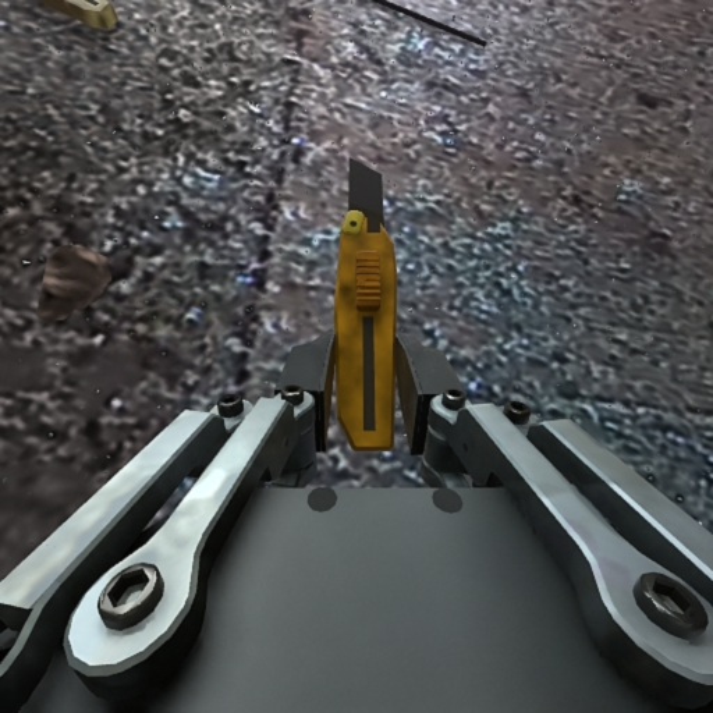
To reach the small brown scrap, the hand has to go left.
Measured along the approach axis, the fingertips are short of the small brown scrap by 10.1 centimetres.
